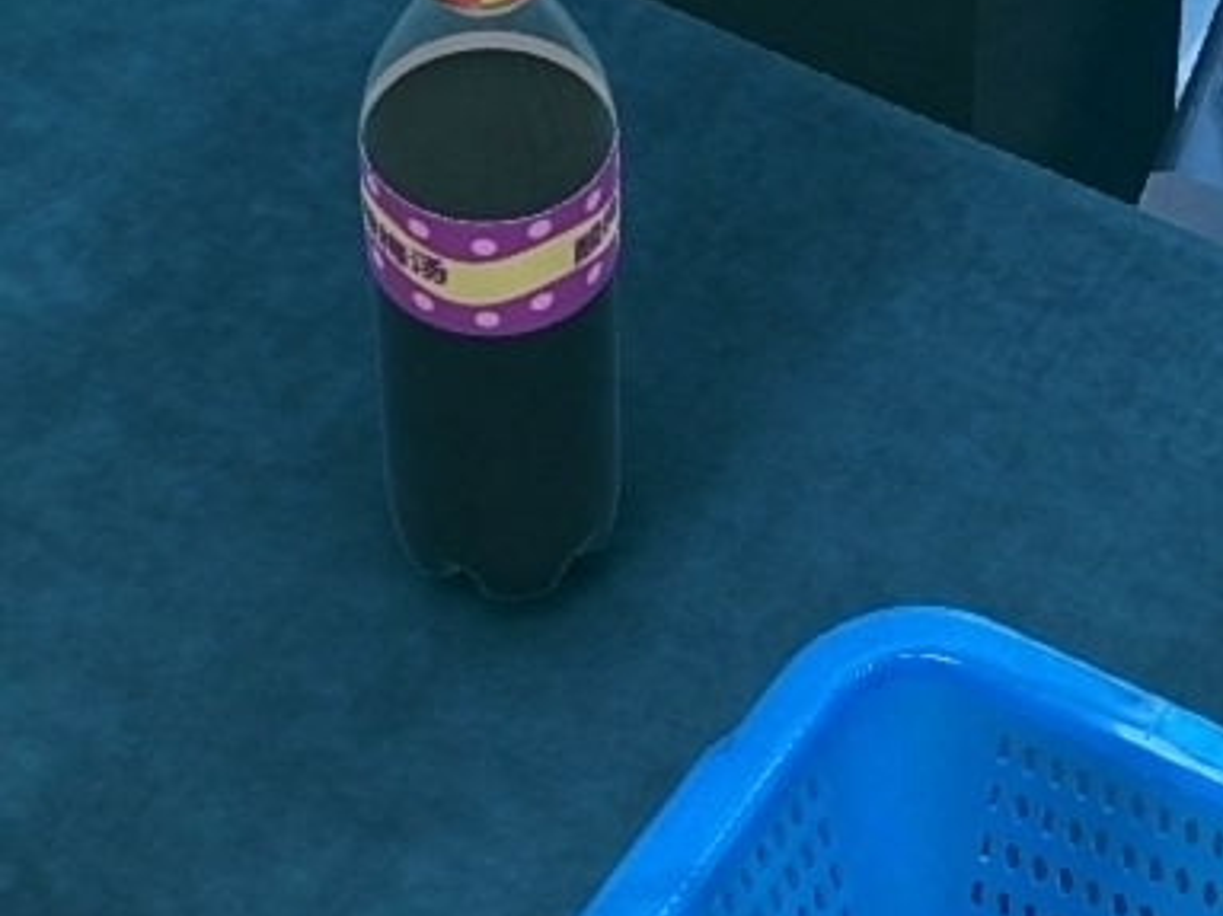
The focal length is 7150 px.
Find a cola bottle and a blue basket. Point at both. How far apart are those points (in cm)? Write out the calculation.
Cola bottle: pixel (531, 209), depth ≈ 174.1 cm
Blue basket: pixel (898, 840), depth ≈ 177.4 cm
Offset across the image ≈ 17.9 cm
Depth offset = 177.4 - 174.1 = 3.3 cm
Total distance = √(offset across the image² + depth offset²) = √(17.9² + 3.3²) = 18.2 cm
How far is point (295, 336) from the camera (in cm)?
192.4
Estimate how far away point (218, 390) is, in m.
1.911
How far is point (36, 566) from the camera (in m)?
1.872
